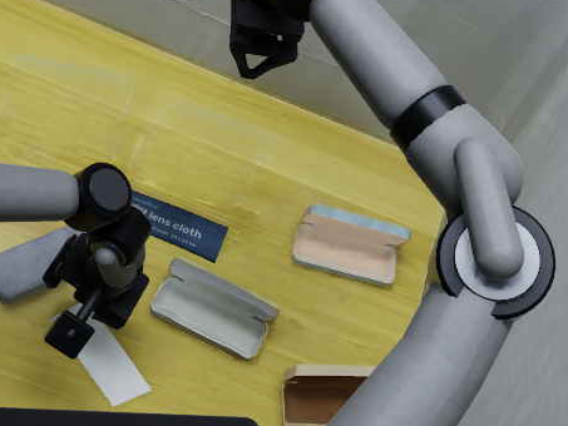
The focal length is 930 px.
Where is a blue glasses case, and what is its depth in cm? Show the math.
Position in the image: (332, 244)
Edges: (297, 230), (397, 257)
Size in the image = √((397 − 297)² + (257 − 230)²) = 104 px
True size ≈ 15.8 cm
Depth = focal length × true size / size in the image = 930 × 15.8 / 104 = 141.3 cm
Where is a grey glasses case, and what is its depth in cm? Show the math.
Position in the image: (199, 308)
Edges: (161, 283), (265, 335)
Size in the image = √((265 − 161)² + (335 − 283)²) = 116 px
True size ≈ 16.1 cm
Depth = focal length × true size / size in the image = 930 × 16.1 / 116 = 129.1 cm
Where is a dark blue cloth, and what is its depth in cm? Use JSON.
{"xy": [163, 213], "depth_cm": 134.5}
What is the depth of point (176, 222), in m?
1.34
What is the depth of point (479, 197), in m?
0.67
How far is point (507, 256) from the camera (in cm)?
65.1
